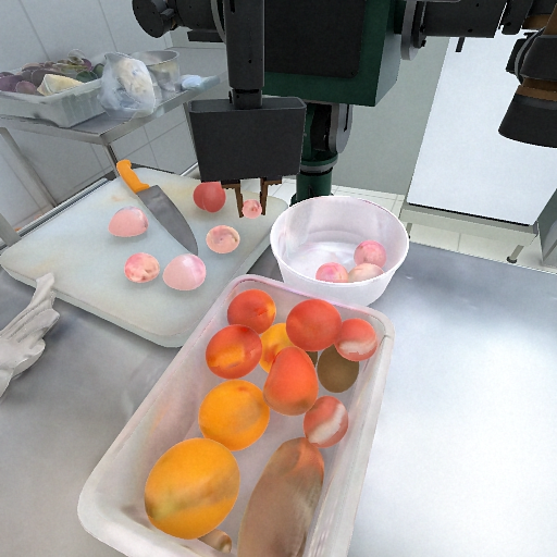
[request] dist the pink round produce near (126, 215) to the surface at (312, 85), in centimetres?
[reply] Roughly 44.9 cm
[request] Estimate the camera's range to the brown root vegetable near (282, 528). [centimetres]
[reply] Roughly 24.5 cm
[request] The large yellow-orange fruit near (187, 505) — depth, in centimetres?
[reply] Roughly 23.5 cm
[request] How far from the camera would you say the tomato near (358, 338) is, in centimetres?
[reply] Roughly 30.5 cm
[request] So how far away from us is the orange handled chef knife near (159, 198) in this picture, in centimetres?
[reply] Roughly 60.4 cm
